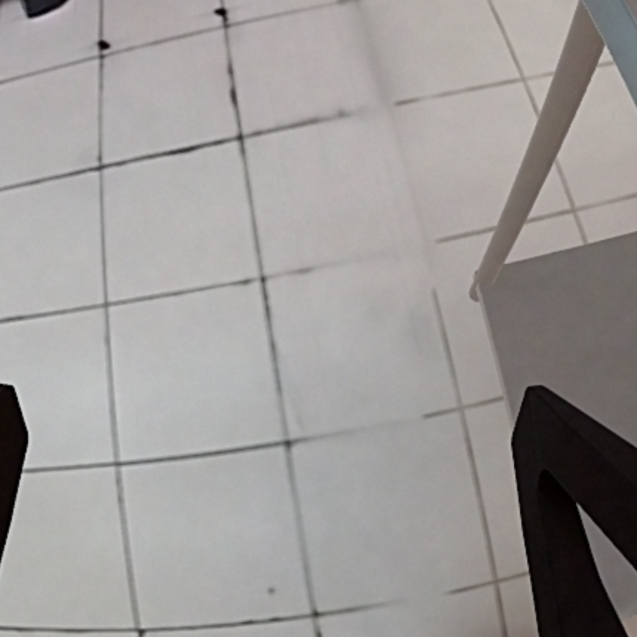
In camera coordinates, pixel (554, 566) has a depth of 3.8 inches.
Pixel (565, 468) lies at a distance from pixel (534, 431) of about 0.5 inches.
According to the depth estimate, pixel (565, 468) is 3.7 inches from the camera.
